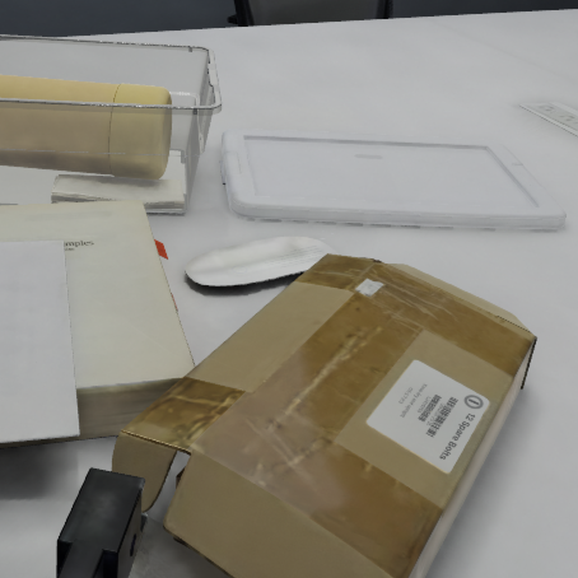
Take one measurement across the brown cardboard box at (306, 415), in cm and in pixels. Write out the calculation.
Actual span ≈ 16.3 cm
Edge pixels: (202, 361), (465, 497)
Span in pixels = √((465 - 202)² + (497 - 361)²) = 296 px
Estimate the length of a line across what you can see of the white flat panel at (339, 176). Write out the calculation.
Actual span ≈ 34.0 cm
Edge pixels: (221, 171), (543, 186)
Span in pixels = √((543 - 221)² + (186 - 171)²) = 322 px
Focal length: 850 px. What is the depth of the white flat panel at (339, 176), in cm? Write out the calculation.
Depth = focal length × actual span / span in pixels = 850 × 34.0 / 322 = 89.8 cm
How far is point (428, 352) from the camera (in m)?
0.532
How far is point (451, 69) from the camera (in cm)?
130.6
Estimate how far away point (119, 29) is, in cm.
241.6
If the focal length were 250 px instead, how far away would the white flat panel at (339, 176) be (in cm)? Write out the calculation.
Depth = focal length × actual span / span in pixels = 250 × 34.0 / 322 = 26.4 cm
